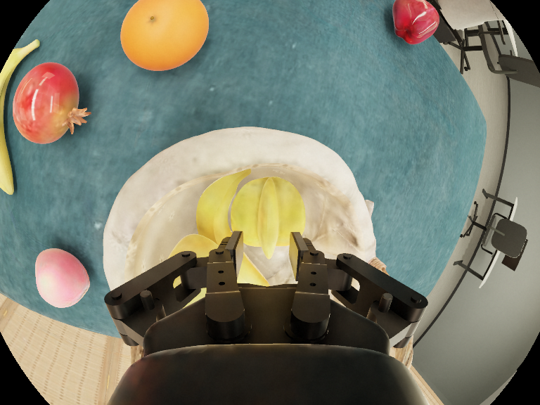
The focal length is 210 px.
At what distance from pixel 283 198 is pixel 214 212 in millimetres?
61

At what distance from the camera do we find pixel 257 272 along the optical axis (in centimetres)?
21.8

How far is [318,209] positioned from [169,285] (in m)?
0.141

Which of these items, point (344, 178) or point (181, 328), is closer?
point (181, 328)

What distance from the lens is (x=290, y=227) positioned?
0.181 meters

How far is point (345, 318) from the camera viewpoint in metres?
0.061

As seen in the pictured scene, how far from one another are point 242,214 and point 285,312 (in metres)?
0.113

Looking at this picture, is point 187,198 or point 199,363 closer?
point 199,363

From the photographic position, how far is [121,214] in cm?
8.2

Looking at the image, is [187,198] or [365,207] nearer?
[365,207]

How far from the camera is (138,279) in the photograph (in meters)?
0.076

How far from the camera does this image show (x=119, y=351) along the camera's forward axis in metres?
0.498

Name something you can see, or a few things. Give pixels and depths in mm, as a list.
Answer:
- red apple [411, 19]: 153 mm
- orange [163, 24]: 92 mm
- ribbed yellow fruit [273, 200]: 156 mm
- red pomegranate [61, 99]: 92 mm
- pink peach [60, 291]: 126 mm

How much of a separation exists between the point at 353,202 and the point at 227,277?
95 mm

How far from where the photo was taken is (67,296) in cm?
13.3

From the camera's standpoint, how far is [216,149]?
0.274 feet

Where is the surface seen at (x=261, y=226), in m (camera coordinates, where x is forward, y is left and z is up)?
(0.158, 0.006, -0.019)

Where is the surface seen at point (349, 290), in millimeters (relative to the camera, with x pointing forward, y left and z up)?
(106, -46, -51)
